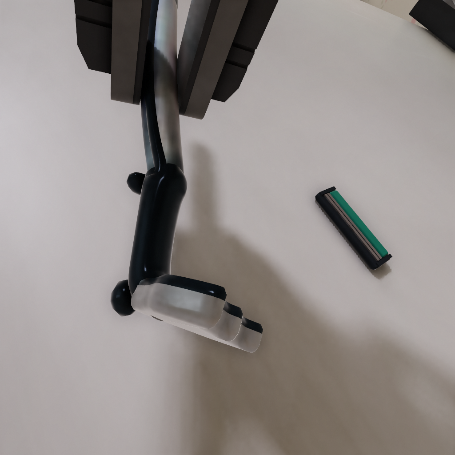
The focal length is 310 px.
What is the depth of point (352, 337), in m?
0.106
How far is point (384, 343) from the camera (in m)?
0.108
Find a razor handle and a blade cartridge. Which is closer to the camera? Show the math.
Razor handle: pixel (226, 321), depth ≈ 4.4 cm
Blade cartridge: pixel (370, 244), depth ≈ 12.6 cm
Compare the depths: 4.4 < 12.6
Answer: razor handle
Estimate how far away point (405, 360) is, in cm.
10.8
